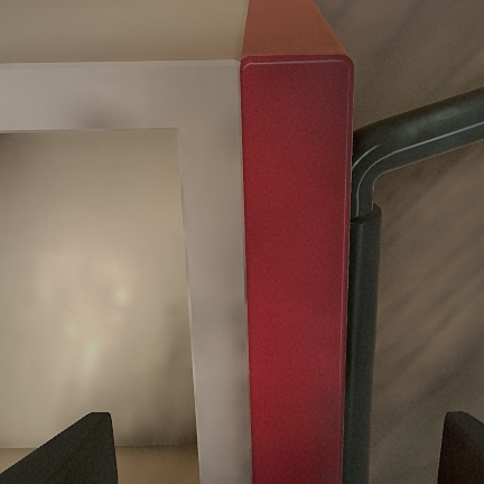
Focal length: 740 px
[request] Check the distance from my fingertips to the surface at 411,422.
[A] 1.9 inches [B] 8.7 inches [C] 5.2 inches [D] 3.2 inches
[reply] D
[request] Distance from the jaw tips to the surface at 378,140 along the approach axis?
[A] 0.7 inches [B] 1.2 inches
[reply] A
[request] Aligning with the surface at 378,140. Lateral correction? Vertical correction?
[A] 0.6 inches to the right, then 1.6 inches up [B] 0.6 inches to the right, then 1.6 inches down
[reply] A
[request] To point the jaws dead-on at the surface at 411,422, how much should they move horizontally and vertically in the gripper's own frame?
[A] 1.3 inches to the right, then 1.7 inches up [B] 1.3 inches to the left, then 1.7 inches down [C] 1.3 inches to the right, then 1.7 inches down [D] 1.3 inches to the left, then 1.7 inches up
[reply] C
